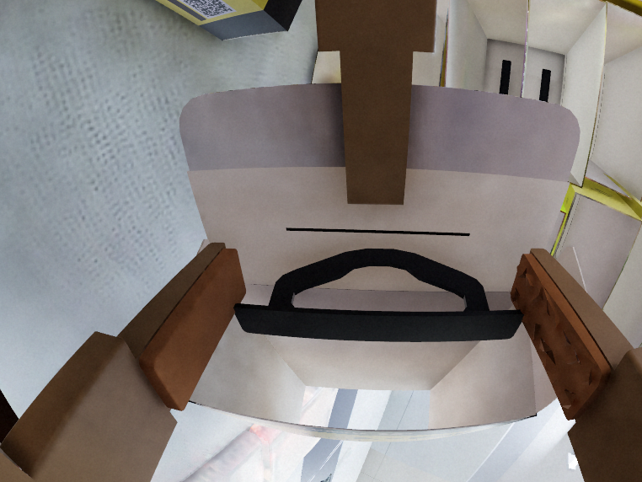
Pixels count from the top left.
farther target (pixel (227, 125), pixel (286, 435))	Pixel (286, 435)
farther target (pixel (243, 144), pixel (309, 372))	Pixel (309, 372)
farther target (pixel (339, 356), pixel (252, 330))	Pixel (339, 356)
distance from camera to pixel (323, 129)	3 in
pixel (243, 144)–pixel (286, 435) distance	12 in
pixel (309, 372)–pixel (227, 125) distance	7 in
